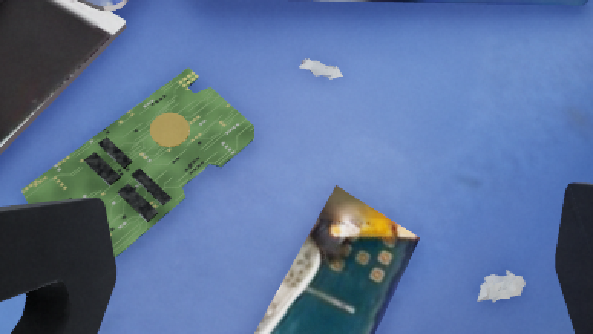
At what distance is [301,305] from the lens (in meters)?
0.21

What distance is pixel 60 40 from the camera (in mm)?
244

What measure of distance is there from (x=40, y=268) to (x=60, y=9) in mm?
203

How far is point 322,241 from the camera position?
219 millimetres

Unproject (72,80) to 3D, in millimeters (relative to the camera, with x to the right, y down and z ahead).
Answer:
(-87, -34, 240)

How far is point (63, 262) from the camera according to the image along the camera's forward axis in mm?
78

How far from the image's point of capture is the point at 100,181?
0.728 ft

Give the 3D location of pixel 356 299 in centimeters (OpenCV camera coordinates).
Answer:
(2.2, 4.9, 21.1)

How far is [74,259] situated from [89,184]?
147 mm

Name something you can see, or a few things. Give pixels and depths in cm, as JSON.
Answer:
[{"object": "teal circuit board", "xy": [333, 313], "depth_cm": 20.8}, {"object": "green circuit board", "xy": [172, 143], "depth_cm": 23.1}]

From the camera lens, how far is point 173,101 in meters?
0.24

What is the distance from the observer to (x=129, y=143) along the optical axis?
0.753ft

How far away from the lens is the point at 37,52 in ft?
0.79
